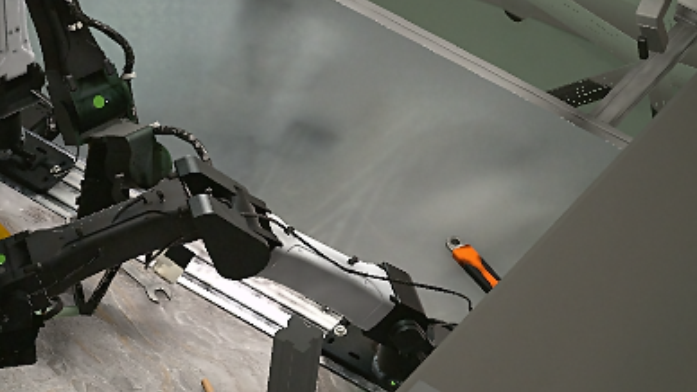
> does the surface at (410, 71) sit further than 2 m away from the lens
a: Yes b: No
a
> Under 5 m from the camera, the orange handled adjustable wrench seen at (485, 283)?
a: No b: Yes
b
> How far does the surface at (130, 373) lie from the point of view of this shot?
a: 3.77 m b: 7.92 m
a
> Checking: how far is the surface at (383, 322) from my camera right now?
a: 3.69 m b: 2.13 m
a
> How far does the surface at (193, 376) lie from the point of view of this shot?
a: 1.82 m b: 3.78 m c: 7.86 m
b
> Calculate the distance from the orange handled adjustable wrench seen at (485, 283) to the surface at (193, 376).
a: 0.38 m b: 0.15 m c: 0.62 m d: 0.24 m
a
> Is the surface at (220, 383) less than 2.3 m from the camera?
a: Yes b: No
b
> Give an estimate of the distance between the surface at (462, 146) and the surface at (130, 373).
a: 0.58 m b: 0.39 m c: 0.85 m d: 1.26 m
a
